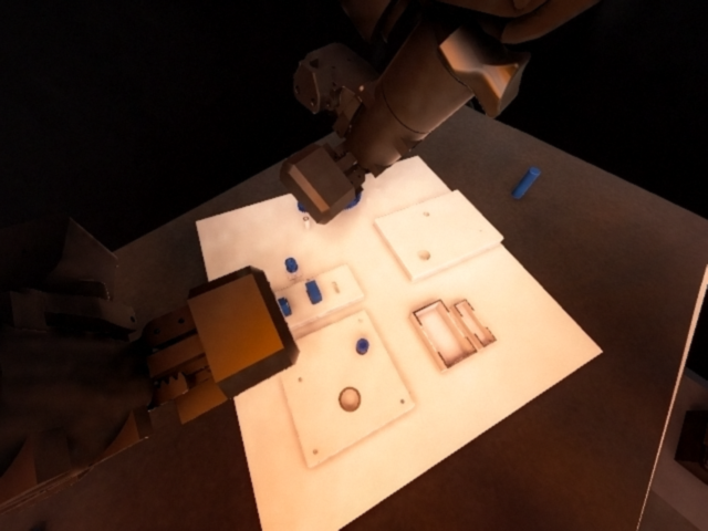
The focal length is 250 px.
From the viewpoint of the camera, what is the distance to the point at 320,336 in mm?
278

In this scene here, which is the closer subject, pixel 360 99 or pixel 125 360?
pixel 125 360

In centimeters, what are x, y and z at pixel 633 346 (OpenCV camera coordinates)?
(32.9, 9.6, 29.9)

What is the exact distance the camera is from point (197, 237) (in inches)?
14.20

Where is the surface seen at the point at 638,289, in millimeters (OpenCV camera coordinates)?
(381, 32, 340)

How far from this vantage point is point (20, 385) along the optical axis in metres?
0.067

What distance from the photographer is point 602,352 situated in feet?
0.966

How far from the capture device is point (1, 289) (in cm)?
9.6

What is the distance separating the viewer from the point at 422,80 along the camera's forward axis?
0.158 m

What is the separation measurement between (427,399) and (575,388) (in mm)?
165

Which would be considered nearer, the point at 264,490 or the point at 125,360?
the point at 125,360

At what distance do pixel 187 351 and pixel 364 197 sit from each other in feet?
1.085

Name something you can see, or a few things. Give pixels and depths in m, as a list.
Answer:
- blue rod (529, 179): 0.389 m

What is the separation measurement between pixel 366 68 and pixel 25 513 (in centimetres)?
47.1

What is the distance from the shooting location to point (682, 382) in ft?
0.926

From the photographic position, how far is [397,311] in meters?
0.305

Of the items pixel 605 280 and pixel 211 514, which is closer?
pixel 211 514

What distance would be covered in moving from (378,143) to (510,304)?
0.825 ft
